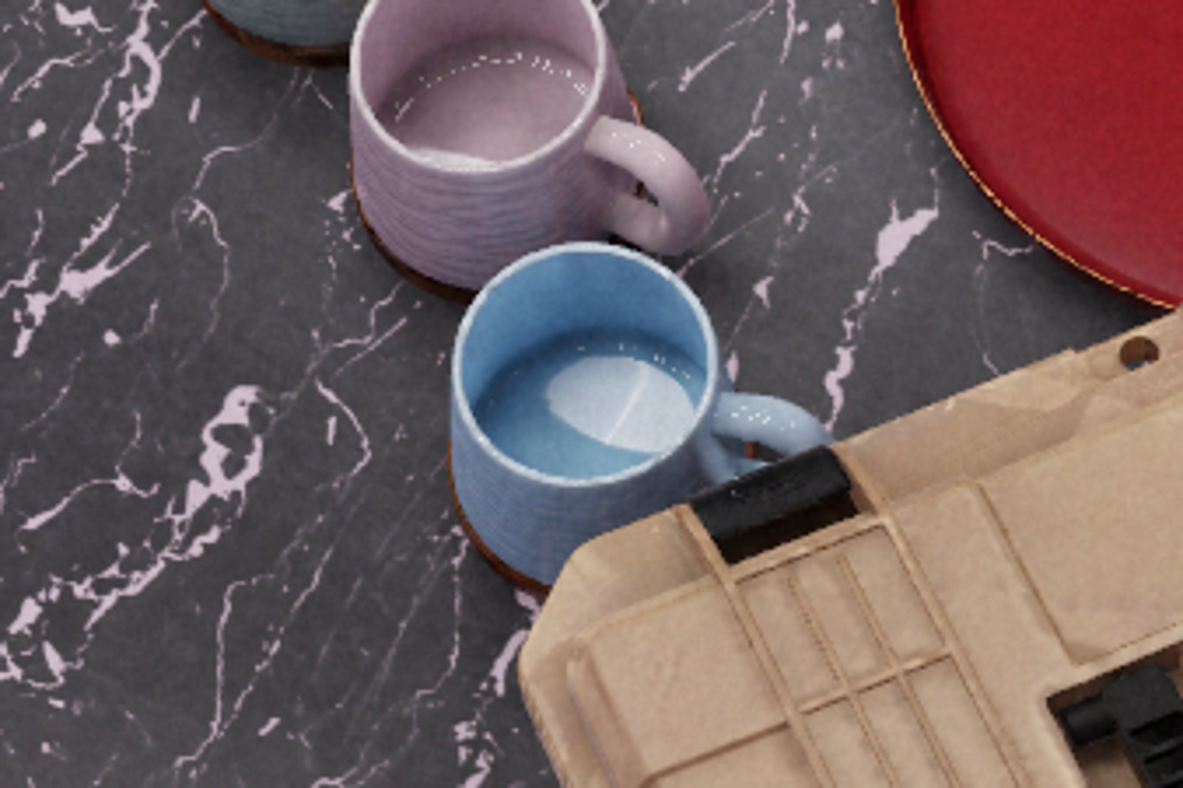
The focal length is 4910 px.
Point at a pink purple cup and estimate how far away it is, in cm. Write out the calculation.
Location: (456, 134)
Edge pixels: (350, 137), (625, 88)
Size in pixels = √((625 − 350)² + (137 − 88)²) = 279 px
Actual size ≈ 9.9 cm
Depth = focal length × actual size / size in pixels = 4910 × 9.9 / 279 = 174.2 cm
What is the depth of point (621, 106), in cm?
173.7
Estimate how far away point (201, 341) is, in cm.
180.4
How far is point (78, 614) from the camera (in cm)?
177.4
